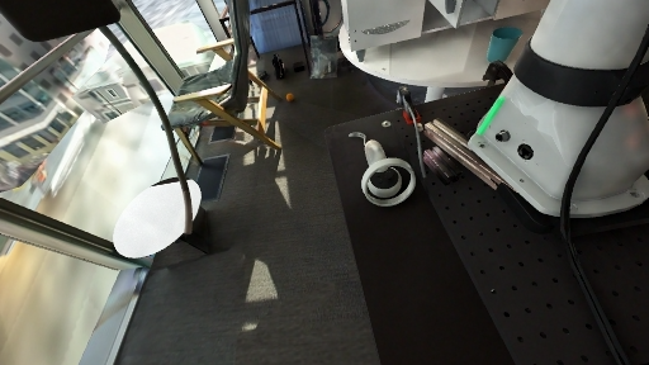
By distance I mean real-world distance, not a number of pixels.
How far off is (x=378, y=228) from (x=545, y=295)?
0.716 ft

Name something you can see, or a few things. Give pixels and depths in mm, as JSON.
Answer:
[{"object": "white ringed gadget", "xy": [382, 180], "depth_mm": 408}, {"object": "teal cup", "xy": [497, 50], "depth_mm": 726}, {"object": "lounge chair", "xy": [194, 96], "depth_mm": 1361}]

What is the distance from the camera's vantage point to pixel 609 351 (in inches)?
9.74

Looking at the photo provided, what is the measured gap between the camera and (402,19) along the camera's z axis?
2.577ft

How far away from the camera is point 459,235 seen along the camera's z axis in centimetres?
34.5

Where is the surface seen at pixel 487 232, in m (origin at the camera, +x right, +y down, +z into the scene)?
(0.240, 0.074, 0.340)

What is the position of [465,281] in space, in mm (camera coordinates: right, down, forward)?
(195, 138, 319)

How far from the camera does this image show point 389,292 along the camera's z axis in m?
0.328

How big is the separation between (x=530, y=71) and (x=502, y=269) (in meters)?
0.258

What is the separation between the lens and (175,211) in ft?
3.756

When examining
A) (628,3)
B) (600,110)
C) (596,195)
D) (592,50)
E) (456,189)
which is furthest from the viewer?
(456,189)

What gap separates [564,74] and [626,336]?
0.968 ft

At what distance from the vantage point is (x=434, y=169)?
41.0 centimetres

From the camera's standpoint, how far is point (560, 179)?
286 mm

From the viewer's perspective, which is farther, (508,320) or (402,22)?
(402,22)

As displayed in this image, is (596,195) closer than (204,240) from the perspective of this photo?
Yes

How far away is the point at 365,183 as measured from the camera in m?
0.370

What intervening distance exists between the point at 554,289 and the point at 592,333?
4.8 cm
